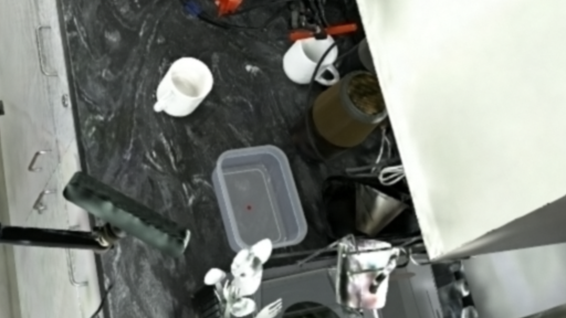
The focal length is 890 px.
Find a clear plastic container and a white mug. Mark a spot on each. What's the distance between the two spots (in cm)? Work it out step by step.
Clear plastic container: pixel (262, 172), depth ≈ 160.4 cm
White mug: pixel (181, 95), depth ≈ 150.1 cm
Offset in the image plane ≈ 19.3 cm
Depth offset = 160.4 − 150.1 = 10.3 cm
Total distance = √(offset in the image plane² + depth offset²) = √(19.3² + 10.3²) = 21.9 cm
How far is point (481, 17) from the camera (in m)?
1.011
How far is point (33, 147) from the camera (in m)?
1.880
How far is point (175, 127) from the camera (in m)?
1.573
